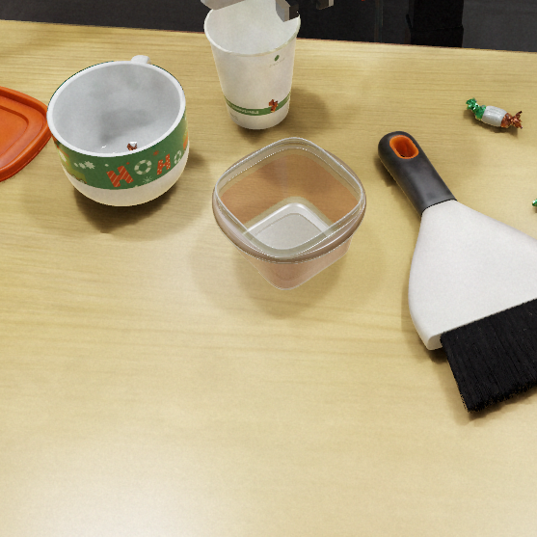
Operator: I'm curious how wide the white mug is. Answer in cm. No need to be exact.
Robot: 12
Operator: Based on this photo, what's the distance between the food tub at pixel (274, 208) and the white mug at pixel (119, 90)? Answer in cm. No need to be exact.
Robot: 19
